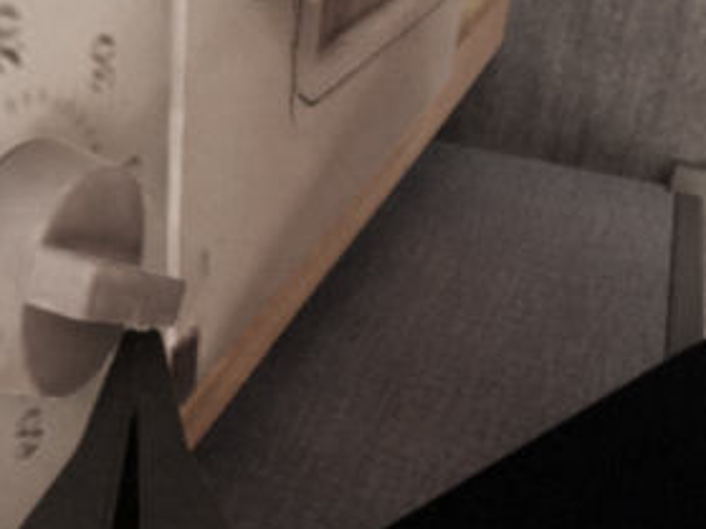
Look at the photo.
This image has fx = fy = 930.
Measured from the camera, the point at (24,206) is 12.8 centimeters away.
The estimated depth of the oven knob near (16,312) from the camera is 12.6 centimeters.
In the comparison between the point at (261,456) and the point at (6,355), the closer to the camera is the point at (6,355).
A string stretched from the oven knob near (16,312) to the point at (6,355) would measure 0.8 centimeters.
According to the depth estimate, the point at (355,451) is 39.7 centimeters from the camera.
